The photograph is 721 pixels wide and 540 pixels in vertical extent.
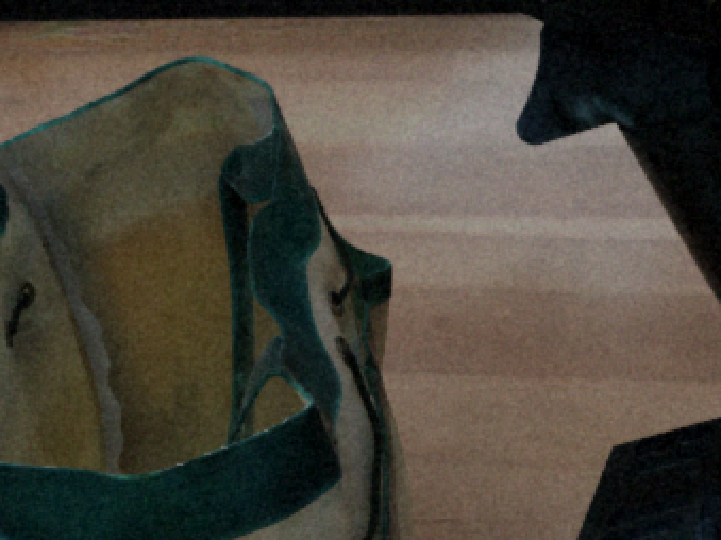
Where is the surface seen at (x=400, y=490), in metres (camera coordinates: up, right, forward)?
(-0.058, 0.011, 0.702)

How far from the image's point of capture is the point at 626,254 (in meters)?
0.913

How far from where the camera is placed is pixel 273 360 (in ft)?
2.136

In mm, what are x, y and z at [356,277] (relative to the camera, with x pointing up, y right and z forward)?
(-2, -1, 771)

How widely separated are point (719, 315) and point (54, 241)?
9.17 inches

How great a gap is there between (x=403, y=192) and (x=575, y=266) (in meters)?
0.088

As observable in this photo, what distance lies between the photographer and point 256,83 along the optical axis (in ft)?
2.526

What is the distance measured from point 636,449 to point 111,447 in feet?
0.649

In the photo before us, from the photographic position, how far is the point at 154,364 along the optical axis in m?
0.813

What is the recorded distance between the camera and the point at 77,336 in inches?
30.89

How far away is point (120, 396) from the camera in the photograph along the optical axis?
0.812m

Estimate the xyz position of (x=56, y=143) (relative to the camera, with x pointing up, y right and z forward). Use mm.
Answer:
(36, -86, 762)

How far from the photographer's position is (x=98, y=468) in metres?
0.794

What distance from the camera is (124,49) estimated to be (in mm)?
1107

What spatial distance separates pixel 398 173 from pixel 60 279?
9.20 inches

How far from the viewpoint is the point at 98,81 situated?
3.568ft
